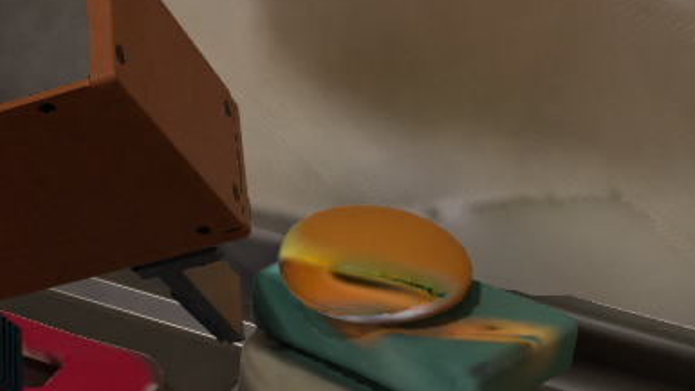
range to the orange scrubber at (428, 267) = 59 centimetres
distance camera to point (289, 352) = 63 centimetres
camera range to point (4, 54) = 34 centimetres
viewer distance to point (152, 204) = 38 centimetres
